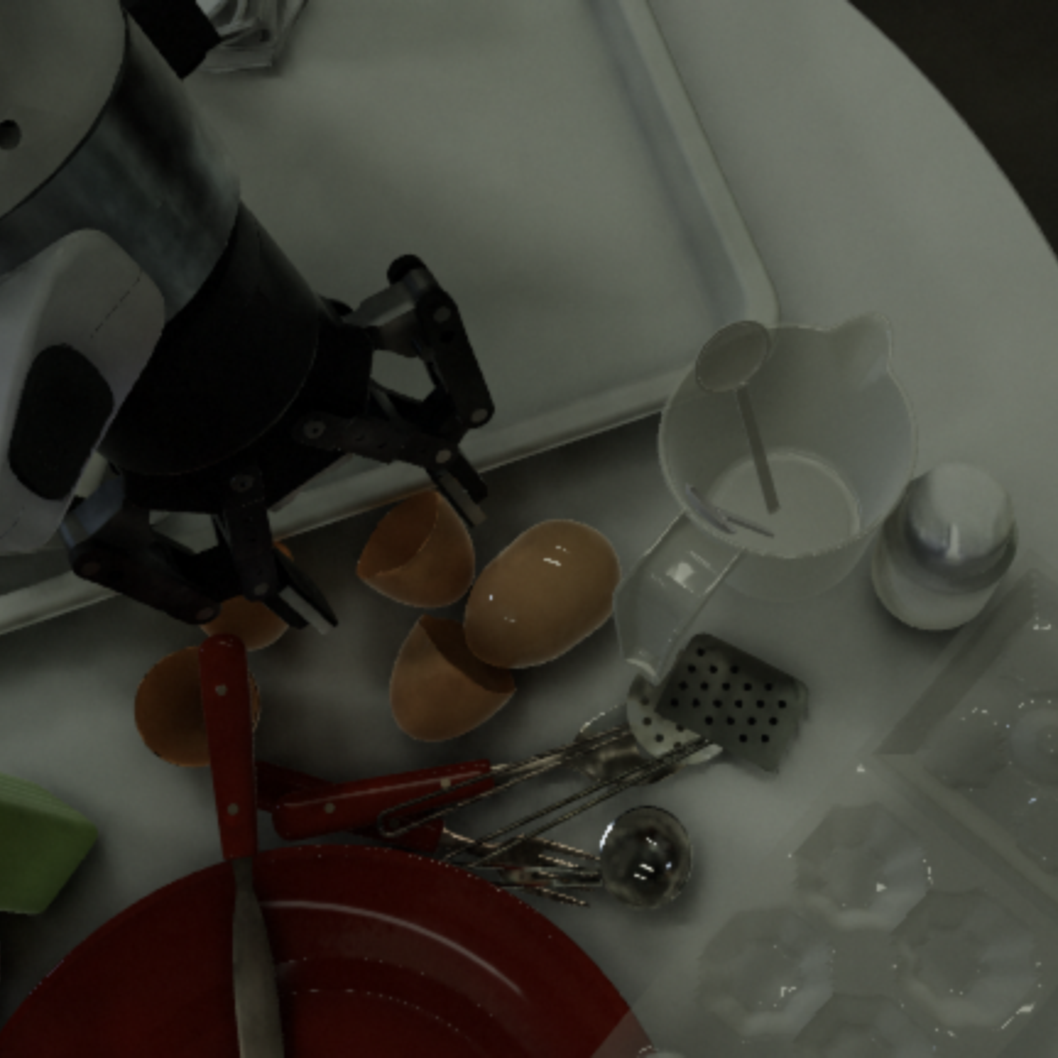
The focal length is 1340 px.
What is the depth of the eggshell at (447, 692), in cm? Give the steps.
Actual span ≈ 3.8 cm
Opposite edges: (401, 648), (479, 722)
Apparent span = sqrt((479 - 401)^2 + (722 - 648)^2) = 108 px
Distance = focal length * actual span / apparent span = 1340 * 3.8 / 108 = 47.1 cm
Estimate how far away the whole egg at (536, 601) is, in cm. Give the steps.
Actual span ≈ 6.3 cm
Opposite edges: (476, 656), (605, 539)
Apparent span = sqrt((605 - 476)^2 + (656 - 539)^2) = 174 px
Distance = focal length * actual span / apparent span = 1340 * 6.3 / 174 = 48.5 cm
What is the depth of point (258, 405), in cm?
34.7
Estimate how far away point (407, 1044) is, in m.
0.460
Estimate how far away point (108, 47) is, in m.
0.278
